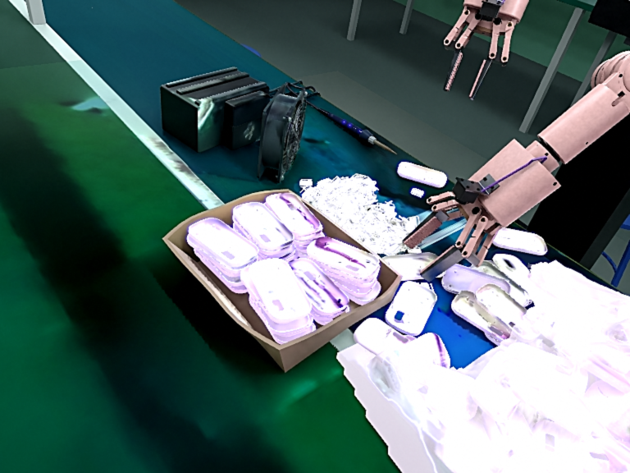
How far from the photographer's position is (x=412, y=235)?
2.214ft

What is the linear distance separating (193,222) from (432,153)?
2.129 m

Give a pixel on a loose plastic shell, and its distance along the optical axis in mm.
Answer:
[517, 237], 771 mm

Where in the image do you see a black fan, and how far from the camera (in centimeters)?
(276, 140), 73.9 centimeters

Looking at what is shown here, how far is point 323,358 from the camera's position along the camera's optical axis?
52.7cm

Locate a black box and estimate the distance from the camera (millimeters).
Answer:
(204, 123), 791 millimeters

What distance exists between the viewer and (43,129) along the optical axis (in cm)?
78.8

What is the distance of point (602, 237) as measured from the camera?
3.470 ft

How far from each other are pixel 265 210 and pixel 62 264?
0.251 m

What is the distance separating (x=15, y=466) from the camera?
1.308 feet

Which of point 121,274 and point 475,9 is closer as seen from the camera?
point 121,274

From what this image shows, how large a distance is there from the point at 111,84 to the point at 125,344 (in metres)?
0.660

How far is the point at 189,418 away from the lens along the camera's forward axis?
1.484ft

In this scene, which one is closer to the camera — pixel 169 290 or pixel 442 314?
pixel 169 290

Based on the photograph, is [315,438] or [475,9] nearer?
[315,438]

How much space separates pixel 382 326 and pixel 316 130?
0.500 m

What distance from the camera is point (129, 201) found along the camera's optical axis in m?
0.681

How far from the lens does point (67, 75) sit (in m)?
0.946

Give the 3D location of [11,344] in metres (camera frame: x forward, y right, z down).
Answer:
(0.483, -0.303, 0.108)

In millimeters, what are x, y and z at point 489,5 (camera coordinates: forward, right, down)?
(674, 243, -322)
